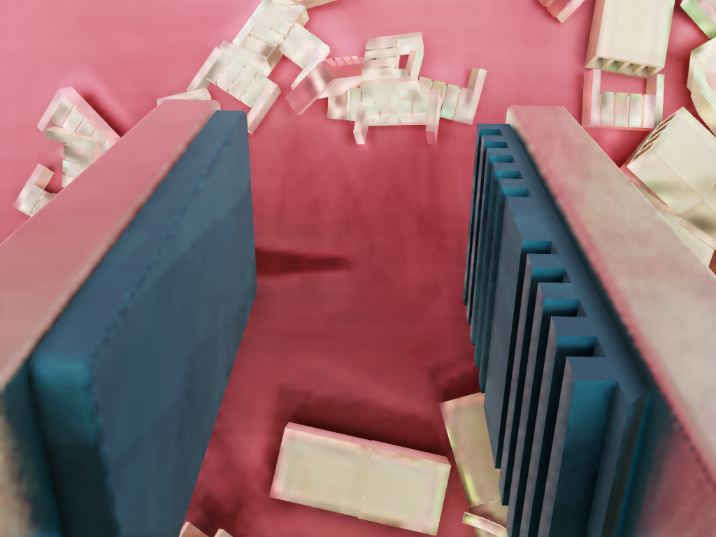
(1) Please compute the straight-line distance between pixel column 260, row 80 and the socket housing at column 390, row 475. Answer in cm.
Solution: My estimate is 6.0 centimeters.
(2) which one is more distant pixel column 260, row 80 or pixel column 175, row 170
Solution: The farther one is pixel column 260, row 80.
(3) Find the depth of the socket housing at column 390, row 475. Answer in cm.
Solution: Depth: 10.4 centimeters.
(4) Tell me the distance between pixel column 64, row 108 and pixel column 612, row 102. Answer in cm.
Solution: Approximately 7.9 centimeters.
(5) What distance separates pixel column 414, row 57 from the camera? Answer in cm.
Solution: Somewhere near 10.6 centimeters.
